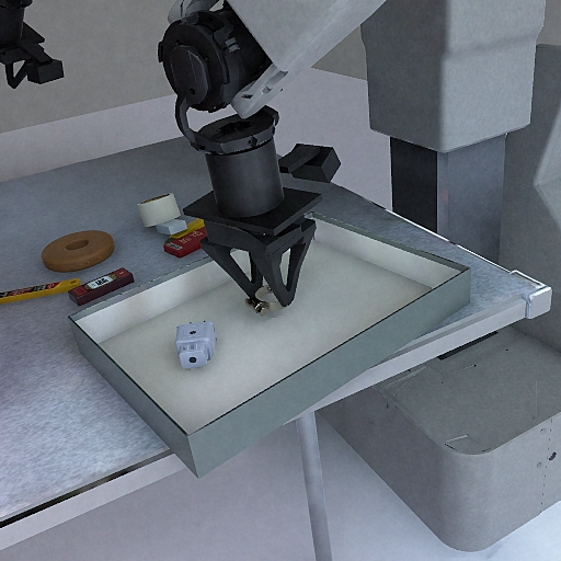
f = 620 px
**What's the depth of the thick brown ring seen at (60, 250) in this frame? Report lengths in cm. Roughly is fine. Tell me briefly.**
Approximately 74 cm.

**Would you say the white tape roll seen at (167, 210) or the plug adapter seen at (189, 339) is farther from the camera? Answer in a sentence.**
My answer is the white tape roll.

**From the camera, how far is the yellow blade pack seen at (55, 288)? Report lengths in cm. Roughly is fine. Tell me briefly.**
68 cm.

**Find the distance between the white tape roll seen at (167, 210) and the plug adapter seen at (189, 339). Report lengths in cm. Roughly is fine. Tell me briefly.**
Roughly 30 cm.

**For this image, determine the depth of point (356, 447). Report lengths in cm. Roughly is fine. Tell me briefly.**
Roughly 107 cm from the viewpoint.

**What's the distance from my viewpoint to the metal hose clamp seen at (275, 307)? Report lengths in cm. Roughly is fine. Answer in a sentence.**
The depth is 57 cm.

